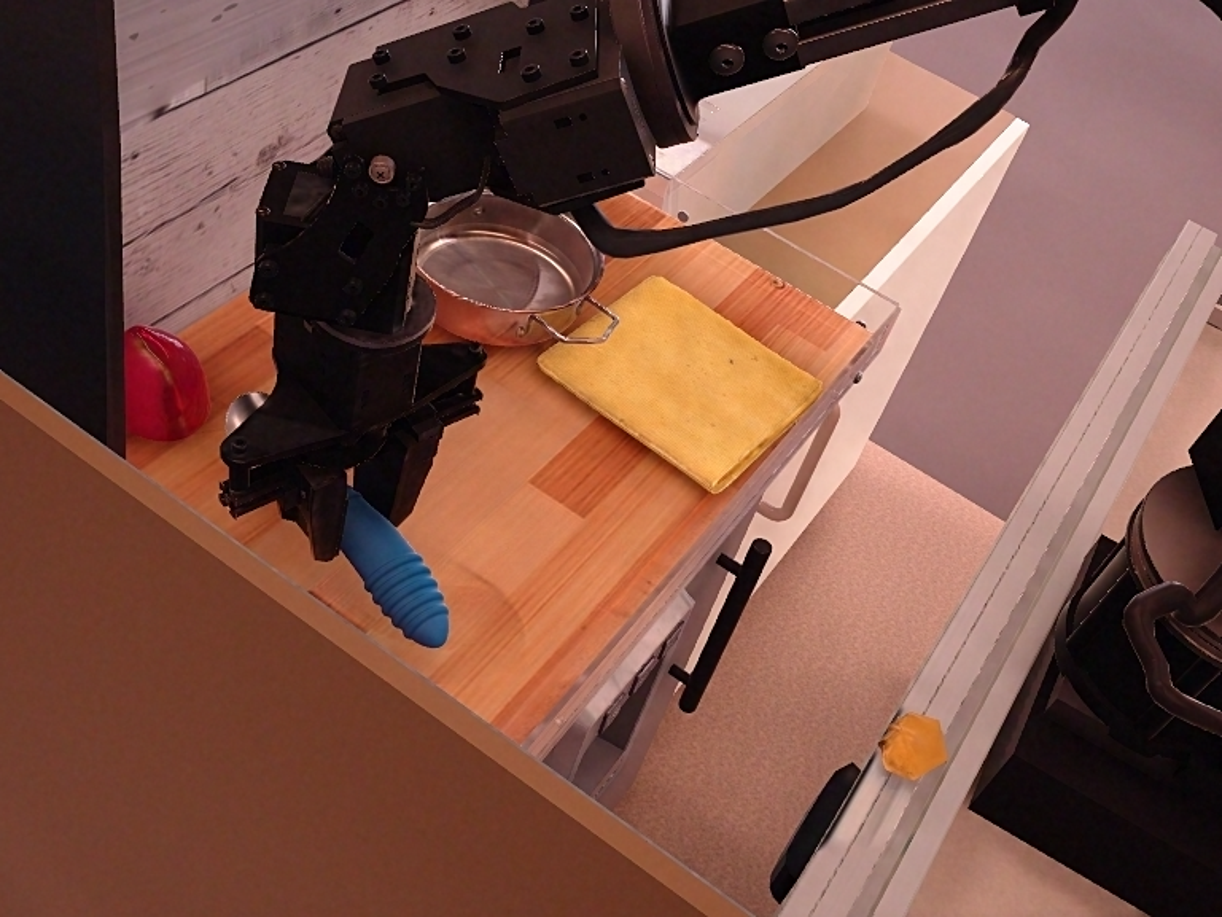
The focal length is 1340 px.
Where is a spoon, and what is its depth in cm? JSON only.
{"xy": [379, 553], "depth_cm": 47.0}
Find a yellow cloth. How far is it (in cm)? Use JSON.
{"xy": [699, 365], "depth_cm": 65.5}
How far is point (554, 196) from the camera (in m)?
0.335
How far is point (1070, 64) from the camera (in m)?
2.148
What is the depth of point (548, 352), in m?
0.639
